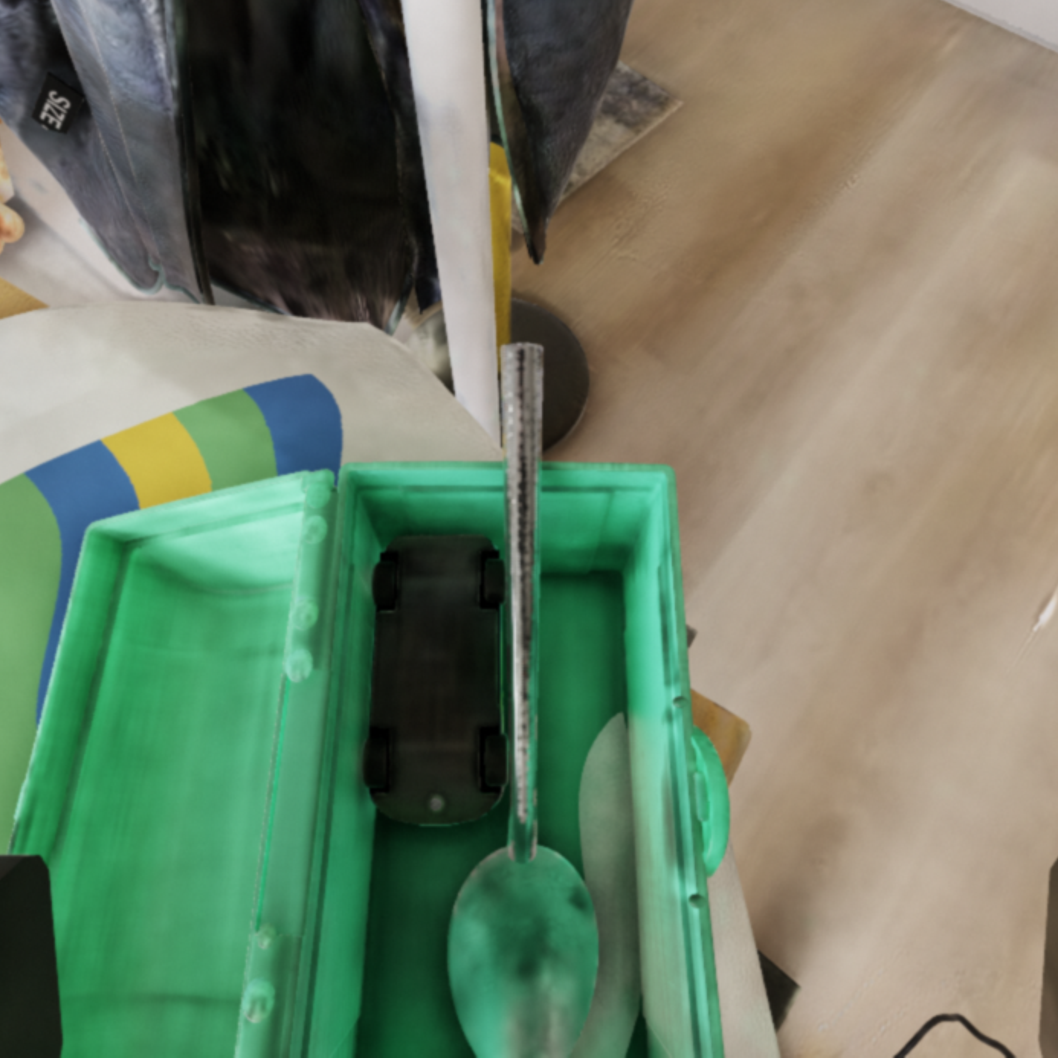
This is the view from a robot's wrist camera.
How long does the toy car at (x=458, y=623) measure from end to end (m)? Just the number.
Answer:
0.067
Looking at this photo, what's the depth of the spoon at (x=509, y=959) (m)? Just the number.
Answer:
0.184
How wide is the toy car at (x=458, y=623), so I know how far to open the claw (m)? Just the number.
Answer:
0.031
